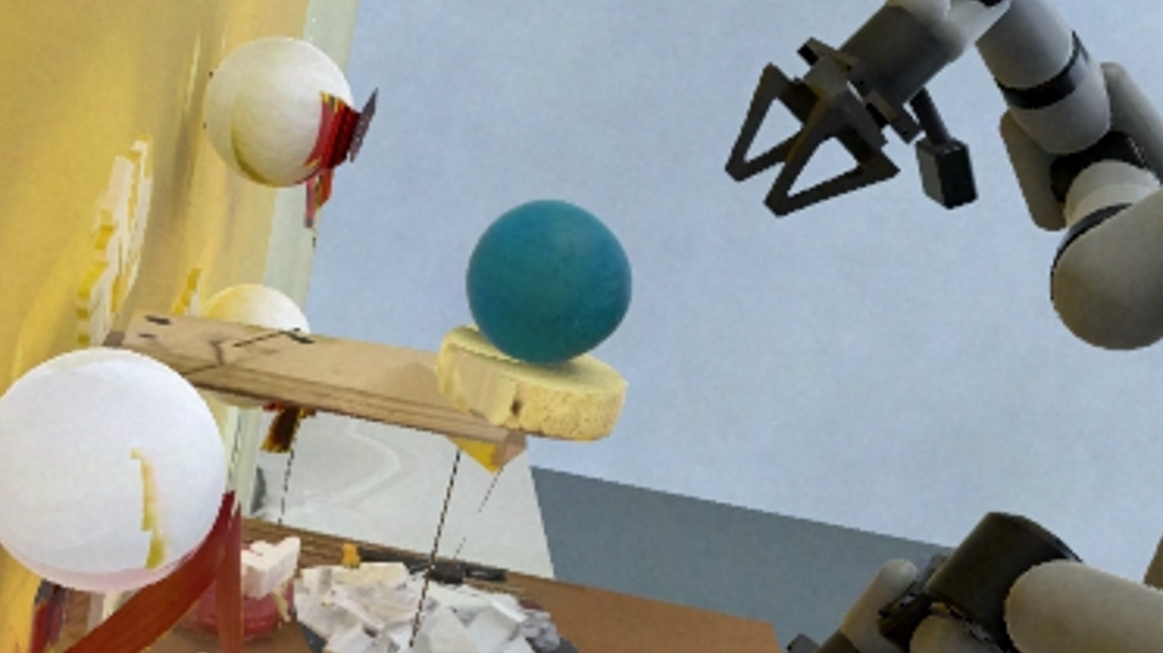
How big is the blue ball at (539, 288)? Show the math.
Real span ≈ 8.1 cm
Edge pixels: (487, 341), (604, 225)
Span in pixels = sqrt((604 - 487)^2 + (341 - 225)^2) = 165 px
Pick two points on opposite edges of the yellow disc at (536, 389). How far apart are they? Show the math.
Real span ≈ 9.5 cm
Edge pixels: (438, 364), (621, 411)
Span in pixels = sqrt((621 - 438)^2 + (411 - 364)^2) = 189 px
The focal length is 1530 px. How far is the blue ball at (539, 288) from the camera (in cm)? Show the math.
Distance from the camera = focal length * real span / span in pixels = 1530 * 8.1 / 165 = 75.1 cm
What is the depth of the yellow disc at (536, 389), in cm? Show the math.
Distance from the camera = focal length * real span / span in pixels = 1530 * 9.5 / 189 = 76.9 cm
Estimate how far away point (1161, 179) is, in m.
1.187
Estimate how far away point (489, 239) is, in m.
0.762
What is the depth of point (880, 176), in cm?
96.6
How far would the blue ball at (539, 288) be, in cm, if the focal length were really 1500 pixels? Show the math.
Distance from the camera = focal length * real span / span in pixels = 1500 * 8.1 / 165 = 73.6 cm
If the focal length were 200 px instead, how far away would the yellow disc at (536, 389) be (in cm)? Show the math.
Distance from the camera = focal length * real span / span in pixels = 200 * 9.5 / 189 = 10.1 cm
